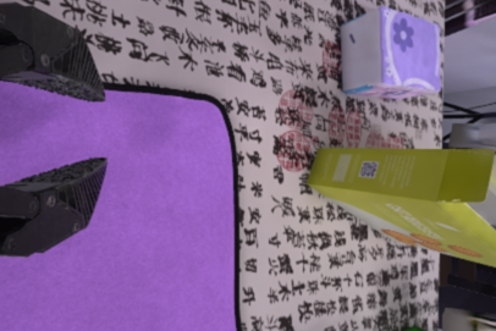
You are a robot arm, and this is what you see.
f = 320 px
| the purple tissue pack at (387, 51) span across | 0.136 meters |
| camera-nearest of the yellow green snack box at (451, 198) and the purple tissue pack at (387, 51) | the yellow green snack box |
